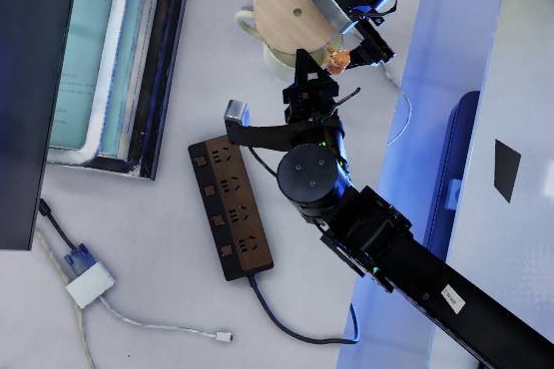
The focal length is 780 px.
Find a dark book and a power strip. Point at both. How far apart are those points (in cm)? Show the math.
Dark book: at (137, 149), depth ~ 104.4 cm
Power strip: at (228, 229), depth ~ 104.7 cm
Difference across the image ~ 16.3 cm
Depth difference = 104.7 - 104.4 = 0.3 cm
Distance = sqrt(difference across the image**2 + depth difference**2) = sqrt(16.3**2 + 0.3**2) = 16.3 cm
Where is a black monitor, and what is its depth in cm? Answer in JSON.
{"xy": [7, 155], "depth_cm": 78.1}
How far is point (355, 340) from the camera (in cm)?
106.0
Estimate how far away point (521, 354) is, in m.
0.649
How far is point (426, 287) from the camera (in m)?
0.724
